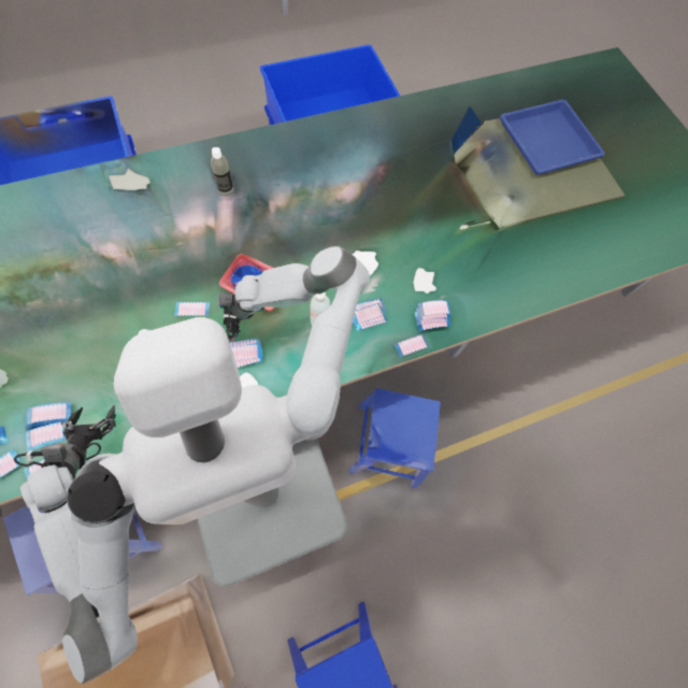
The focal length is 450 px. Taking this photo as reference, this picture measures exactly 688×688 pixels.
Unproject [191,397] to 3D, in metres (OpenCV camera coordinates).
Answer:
(-0.191, 0.067, 0.567)

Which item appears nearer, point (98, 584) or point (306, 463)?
point (98, 584)

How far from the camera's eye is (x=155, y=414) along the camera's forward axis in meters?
0.561

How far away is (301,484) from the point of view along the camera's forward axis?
6.254 feet

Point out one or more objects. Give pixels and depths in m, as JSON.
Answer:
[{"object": "red plastic basket", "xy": [242, 260], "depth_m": 1.674}, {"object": "blue stool", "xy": [398, 423], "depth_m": 1.864}]

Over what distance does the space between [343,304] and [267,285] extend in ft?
0.960

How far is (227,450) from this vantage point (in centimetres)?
85.2

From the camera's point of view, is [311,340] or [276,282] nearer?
[311,340]

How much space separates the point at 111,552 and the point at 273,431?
0.385 metres

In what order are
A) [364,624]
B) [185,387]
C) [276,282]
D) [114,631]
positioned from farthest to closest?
[364,624]
[276,282]
[114,631]
[185,387]

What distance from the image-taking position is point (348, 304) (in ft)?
3.356

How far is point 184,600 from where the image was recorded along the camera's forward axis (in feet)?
5.737

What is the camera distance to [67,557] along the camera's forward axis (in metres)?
0.951

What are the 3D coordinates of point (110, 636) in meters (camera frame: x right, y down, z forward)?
(-0.467, 0.585, 0.900)

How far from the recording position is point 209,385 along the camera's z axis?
569mm

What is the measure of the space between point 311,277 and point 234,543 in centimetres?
124.9

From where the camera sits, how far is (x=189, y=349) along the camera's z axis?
0.563 m

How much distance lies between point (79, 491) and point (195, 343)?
0.464 metres
